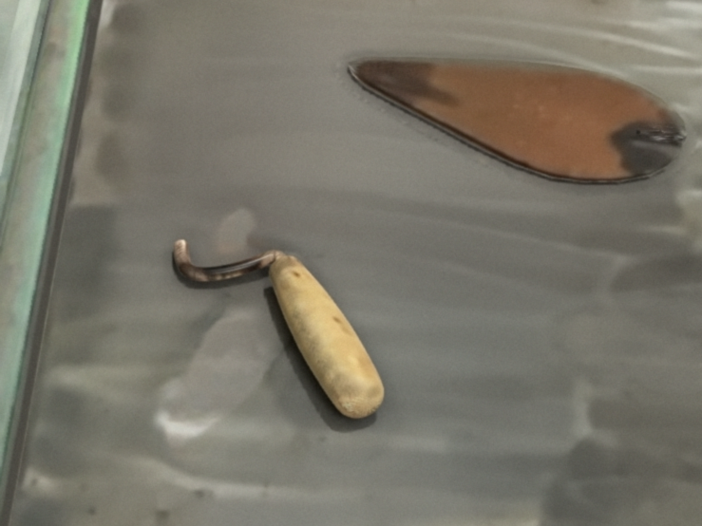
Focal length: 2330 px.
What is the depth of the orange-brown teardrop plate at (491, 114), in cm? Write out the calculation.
Physical size ~ 20.9 cm
Edges: (380, 95), (684, 141)
Apparent size = sqrt((684 - 380)**2 + (141 - 95)**2) = 307 px
Distance from the camera = focal length * physical size / apparent size = 2330 * 20.9 / 307 = 158.6 cm
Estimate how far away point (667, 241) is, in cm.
149.7
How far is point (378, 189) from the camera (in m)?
1.518
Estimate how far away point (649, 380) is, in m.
1.399
